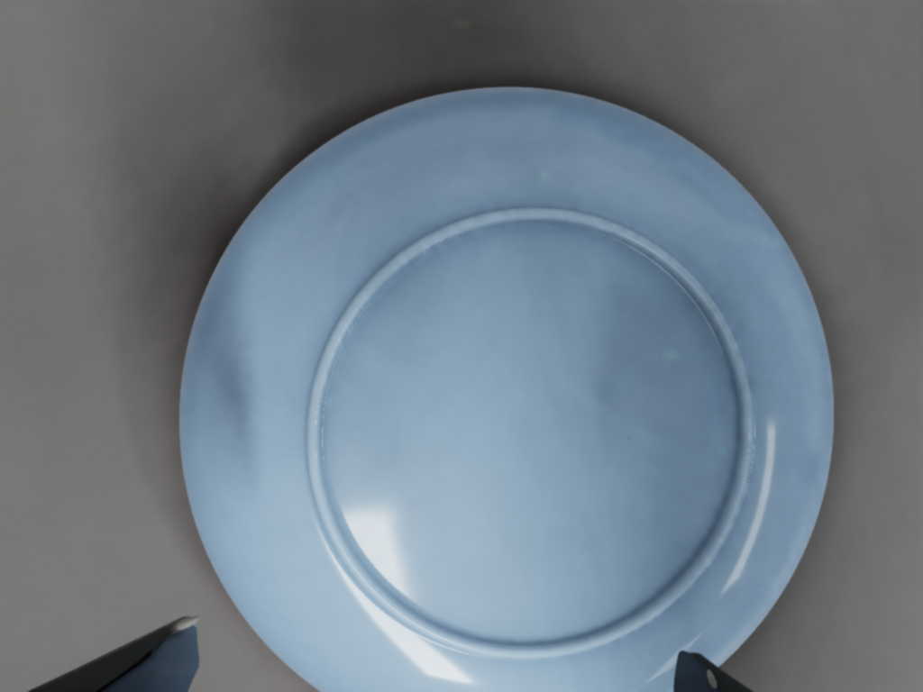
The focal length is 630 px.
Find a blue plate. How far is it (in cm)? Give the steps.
Pixel: (599, 408)
Opposite edges: (180, 389), (832, 389)
Size in the image = 832 - 180 = 652 px
Actual size: about 17.6 cm
Distance = focal length * actual size / size in the image = 630 * 17.6 / 652 = 17.0 cm
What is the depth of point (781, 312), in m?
0.173
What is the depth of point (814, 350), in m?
0.177
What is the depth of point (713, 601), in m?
0.174
